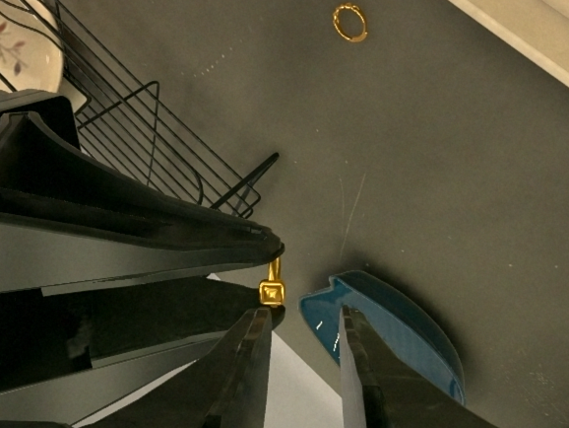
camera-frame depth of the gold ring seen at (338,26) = 27.5 cm
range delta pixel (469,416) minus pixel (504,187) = -19.9 cm
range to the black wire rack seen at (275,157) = 39.2 cm
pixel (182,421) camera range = 7.3 cm
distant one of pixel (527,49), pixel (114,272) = Pixel (527,49)
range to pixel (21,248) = 12.4 cm
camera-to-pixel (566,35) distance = 19.0 cm
